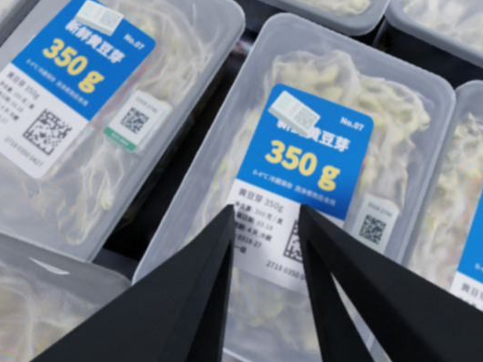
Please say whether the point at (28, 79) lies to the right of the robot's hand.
Nope

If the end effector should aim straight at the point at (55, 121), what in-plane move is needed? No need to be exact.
11 centimetres left, 3 centimetres up

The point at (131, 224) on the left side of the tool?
Yep

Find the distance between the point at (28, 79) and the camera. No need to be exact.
~10 centimetres

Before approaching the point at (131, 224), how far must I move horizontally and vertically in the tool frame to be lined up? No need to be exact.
10 centimetres left, 5 centimetres down

